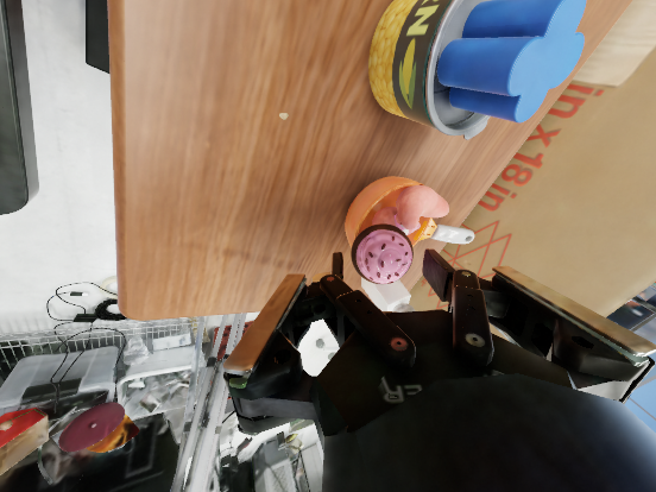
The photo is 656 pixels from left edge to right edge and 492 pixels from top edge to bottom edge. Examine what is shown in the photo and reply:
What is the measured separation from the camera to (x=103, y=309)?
1014mm

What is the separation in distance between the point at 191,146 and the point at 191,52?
44 millimetres

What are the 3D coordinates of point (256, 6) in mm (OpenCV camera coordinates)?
(-33, -115, 112)

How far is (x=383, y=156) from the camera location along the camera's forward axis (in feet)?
0.61

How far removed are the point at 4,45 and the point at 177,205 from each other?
100 mm

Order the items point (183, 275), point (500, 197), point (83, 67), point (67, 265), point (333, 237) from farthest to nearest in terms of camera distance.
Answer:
point (67, 265), point (83, 67), point (500, 197), point (333, 237), point (183, 275)

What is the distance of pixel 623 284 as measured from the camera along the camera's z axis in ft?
0.66

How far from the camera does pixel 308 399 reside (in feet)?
0.24

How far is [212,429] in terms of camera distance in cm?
69.1

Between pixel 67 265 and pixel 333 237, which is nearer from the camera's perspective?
pixel 333 237

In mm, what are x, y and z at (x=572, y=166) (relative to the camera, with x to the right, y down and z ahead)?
(282, -91, 228)

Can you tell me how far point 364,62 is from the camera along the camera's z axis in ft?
0.46

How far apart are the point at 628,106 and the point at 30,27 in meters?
1.06

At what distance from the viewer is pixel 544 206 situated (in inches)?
9.71

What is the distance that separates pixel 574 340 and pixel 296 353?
101 millimetres

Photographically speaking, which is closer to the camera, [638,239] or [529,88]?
[529,88]

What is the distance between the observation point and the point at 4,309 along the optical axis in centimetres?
90.0
